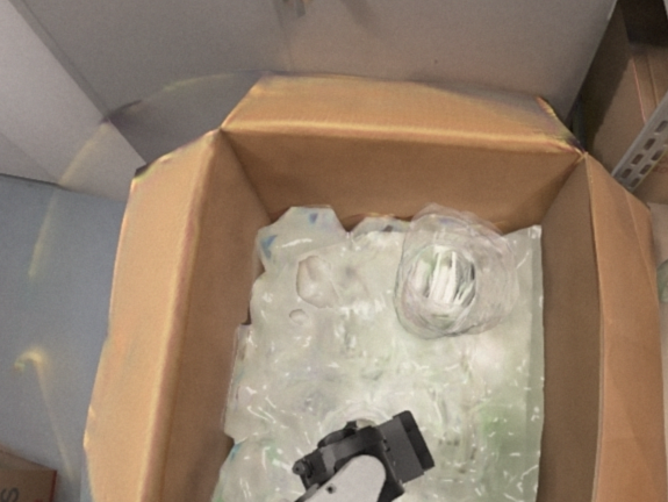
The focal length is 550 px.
The filled clear bag @ <428, 286> lies at roughly 68.0 cm from the camera.
The surface at <93, 464> sits 59.6 cm from the camera.
The surface at <78, 374> and the surface at <641, 501> sit about 146.9 cm from each other.
The distance between the lens and the surface at <138, 41> is 78.5 cm.
